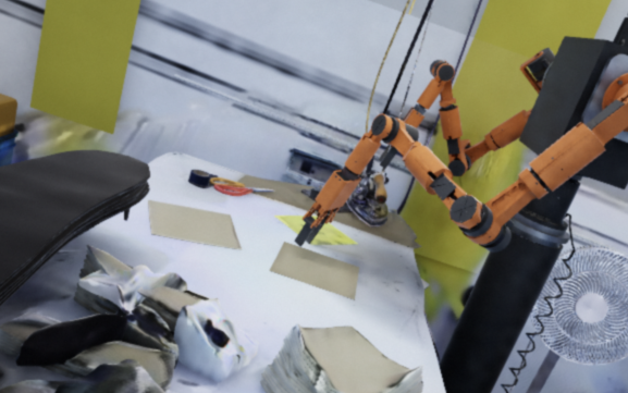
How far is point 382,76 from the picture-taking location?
2104 mm

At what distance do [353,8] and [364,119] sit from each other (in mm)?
362

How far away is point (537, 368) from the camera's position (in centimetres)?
233.2

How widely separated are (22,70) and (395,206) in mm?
1381

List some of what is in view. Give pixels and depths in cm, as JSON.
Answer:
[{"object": "white fan", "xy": [612, 305], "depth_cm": 180.2}]

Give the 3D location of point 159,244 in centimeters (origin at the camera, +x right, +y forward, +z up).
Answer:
(-31.6, 126.1, -10.0)

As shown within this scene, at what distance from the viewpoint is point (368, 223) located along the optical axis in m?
1.80

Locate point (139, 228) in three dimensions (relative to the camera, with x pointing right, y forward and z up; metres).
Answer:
(-0.367, 1.306, -0.069)

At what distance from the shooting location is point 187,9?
2.10m

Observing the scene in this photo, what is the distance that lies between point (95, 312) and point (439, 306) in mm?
1593

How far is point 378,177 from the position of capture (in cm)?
188.8

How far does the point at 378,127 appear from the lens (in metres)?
1.31

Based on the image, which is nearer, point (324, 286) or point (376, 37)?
point (324, 286)

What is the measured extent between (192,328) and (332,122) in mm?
1366

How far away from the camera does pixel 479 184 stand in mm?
2169

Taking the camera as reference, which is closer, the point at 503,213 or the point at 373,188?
the point at 503,213

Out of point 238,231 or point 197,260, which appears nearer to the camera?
point 197,260

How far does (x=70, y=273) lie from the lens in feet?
3.44
